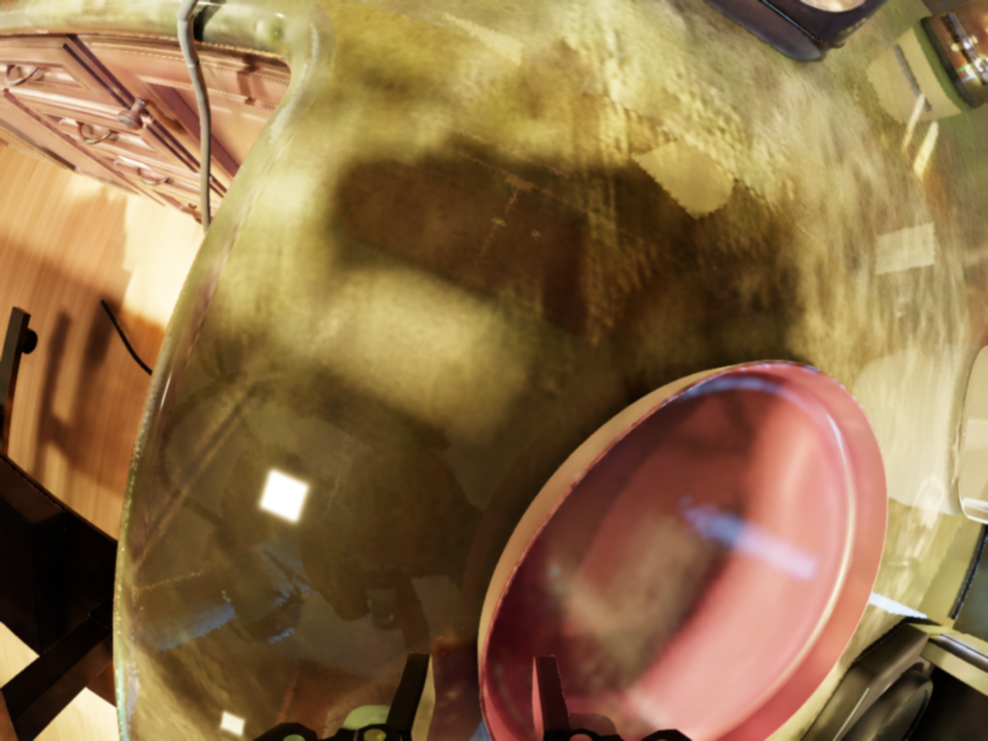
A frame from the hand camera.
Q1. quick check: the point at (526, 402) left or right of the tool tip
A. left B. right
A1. B

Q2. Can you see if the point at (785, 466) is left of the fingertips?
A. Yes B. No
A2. B

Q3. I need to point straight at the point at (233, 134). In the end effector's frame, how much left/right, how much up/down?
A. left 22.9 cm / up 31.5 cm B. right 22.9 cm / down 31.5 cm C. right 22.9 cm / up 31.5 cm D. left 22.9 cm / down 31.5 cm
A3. A

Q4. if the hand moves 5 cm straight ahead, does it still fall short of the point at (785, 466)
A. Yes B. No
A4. B

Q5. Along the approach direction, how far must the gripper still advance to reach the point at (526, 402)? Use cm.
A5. 0.9 cm.

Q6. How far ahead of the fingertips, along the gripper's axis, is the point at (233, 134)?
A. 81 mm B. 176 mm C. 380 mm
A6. B

